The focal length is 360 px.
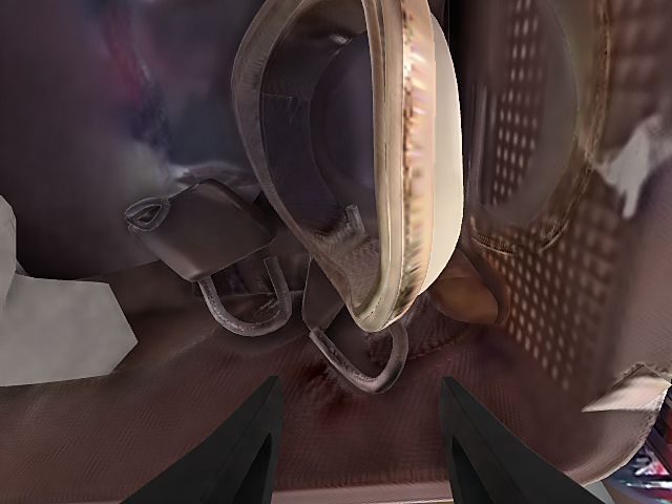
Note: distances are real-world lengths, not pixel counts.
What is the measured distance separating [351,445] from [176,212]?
0.350 feet

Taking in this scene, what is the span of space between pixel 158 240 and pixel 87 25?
75 millimetres

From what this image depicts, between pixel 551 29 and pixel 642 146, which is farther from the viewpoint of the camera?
pixel 551 29

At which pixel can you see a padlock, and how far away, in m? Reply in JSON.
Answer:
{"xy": [314, 308], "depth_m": 0.159}

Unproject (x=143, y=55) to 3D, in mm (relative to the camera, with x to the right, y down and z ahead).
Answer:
(-62, -63, 116)

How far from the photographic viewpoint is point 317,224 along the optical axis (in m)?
0.136

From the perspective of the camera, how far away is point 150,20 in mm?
112

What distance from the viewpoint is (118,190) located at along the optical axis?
0.143m

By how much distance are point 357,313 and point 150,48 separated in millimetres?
106

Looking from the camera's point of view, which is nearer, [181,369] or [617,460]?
[617,460]

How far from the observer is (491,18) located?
0.114 m

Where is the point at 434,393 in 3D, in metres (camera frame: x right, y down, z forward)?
(0.036, 0.051, 0.131)

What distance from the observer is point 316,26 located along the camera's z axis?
0.333ft

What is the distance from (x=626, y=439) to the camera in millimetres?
97

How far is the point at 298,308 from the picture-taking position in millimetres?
179

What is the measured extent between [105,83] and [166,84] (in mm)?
21

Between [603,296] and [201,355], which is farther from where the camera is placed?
[201,355]

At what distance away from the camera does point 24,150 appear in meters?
0.138
